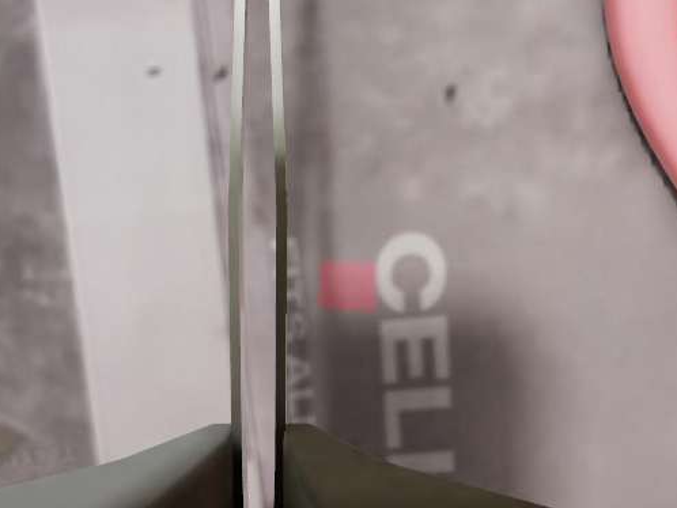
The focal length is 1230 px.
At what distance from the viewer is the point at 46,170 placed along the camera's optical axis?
171mm

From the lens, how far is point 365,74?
170 mm

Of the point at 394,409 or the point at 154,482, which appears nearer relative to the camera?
the point at 154,482

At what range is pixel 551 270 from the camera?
176 millimetres

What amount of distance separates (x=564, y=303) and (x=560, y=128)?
0.025 meters

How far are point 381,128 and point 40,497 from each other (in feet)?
0.347

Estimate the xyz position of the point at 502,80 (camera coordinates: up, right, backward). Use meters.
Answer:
(0.024, 0.023, -0.171)

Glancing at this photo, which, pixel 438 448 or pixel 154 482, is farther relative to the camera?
pixel 438 448

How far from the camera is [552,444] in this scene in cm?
18.1

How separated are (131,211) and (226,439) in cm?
6.9

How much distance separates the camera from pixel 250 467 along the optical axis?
18.0 centimetres

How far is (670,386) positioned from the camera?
18.0 centimetres

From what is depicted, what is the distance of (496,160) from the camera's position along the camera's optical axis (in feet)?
0.568

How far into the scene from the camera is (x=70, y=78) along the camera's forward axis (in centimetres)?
16.9

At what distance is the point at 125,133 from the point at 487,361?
0.061m

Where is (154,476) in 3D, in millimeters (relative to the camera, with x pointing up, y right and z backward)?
(-15, -13, -84)
